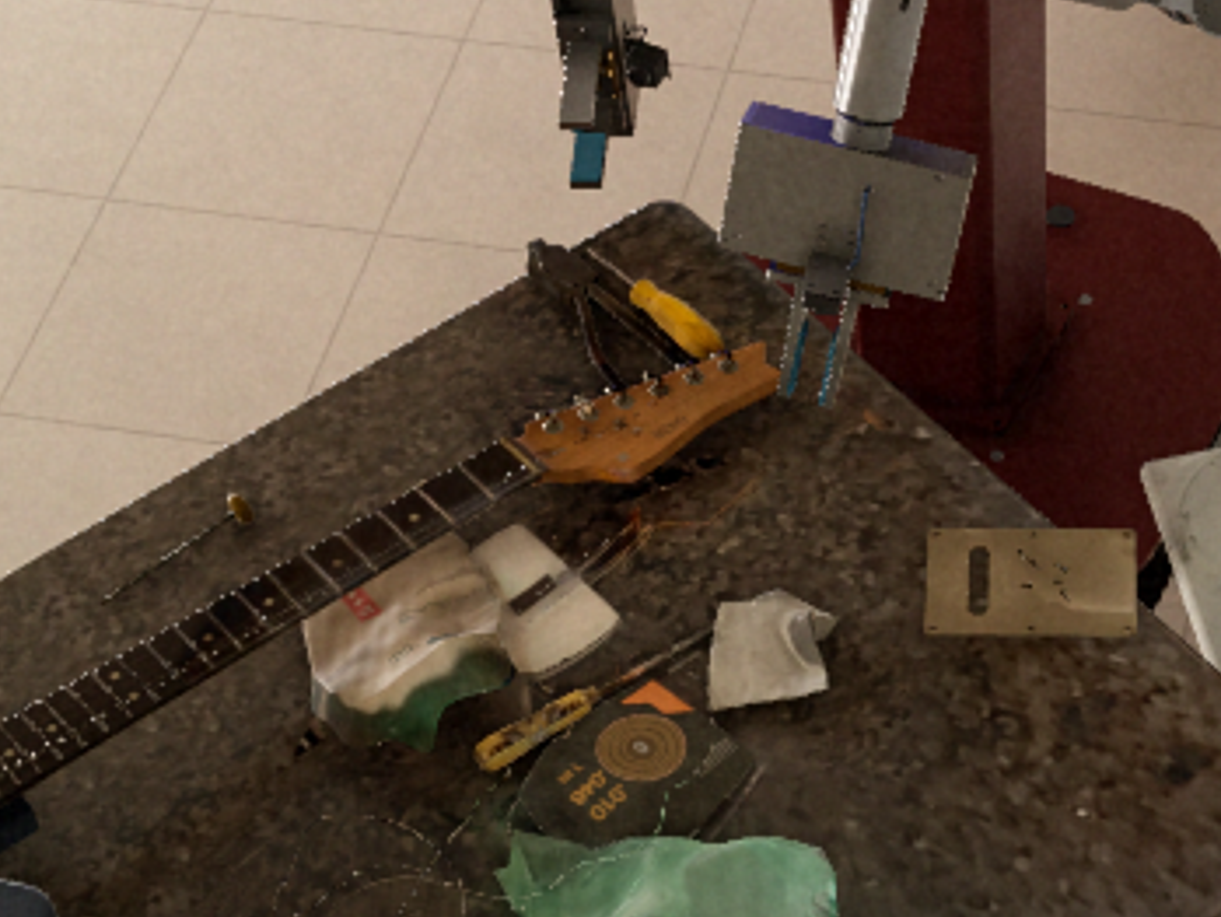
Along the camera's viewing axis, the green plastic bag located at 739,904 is 1.72 m out.
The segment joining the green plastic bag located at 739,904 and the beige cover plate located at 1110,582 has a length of 0.36 m.
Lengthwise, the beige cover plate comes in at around 0.14 m.
